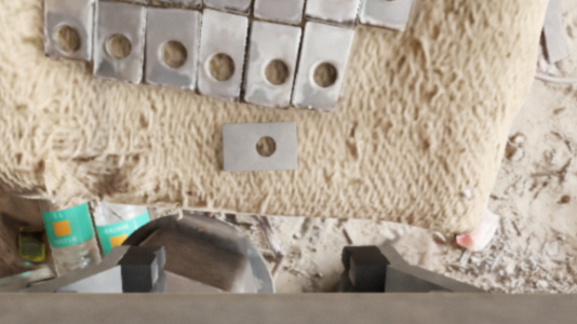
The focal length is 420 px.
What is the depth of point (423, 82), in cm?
20.5
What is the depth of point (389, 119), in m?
0.21
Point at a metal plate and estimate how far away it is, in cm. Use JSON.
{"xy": [242, 134], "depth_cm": 21.3}
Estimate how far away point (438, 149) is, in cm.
21.3
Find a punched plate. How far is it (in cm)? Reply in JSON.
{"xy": [331, 8], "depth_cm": 19.7}
